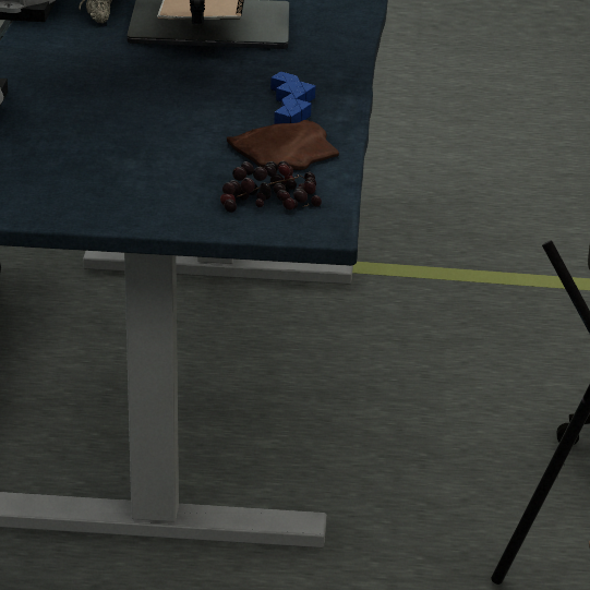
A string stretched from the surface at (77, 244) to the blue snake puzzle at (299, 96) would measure 58 cm.
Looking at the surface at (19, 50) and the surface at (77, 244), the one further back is the surface at (19, 50).
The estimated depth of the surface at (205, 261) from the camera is 413 cm.
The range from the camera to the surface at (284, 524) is 331 cm.
